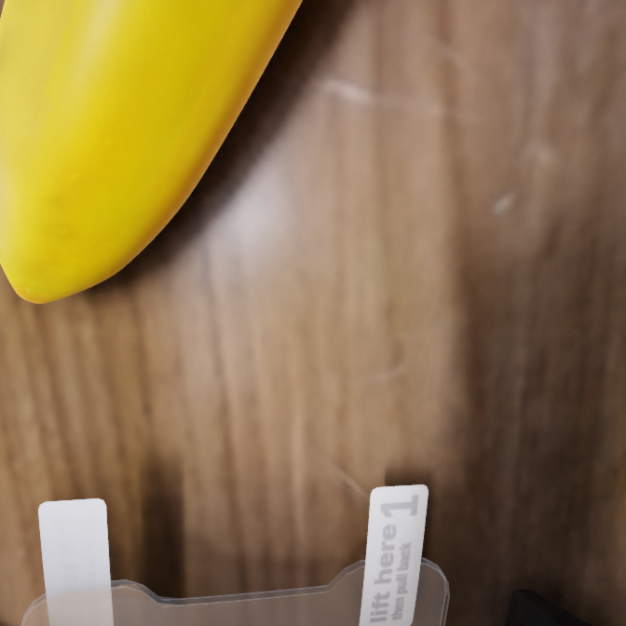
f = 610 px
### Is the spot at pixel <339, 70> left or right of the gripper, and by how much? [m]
Right by 0.015 m

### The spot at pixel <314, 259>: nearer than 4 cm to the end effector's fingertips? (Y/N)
N

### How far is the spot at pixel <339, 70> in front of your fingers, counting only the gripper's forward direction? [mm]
Approximately 21 mm

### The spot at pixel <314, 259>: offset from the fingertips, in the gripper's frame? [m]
Right by 0.012 m, up by 0.058 m and forward by 0.019 m

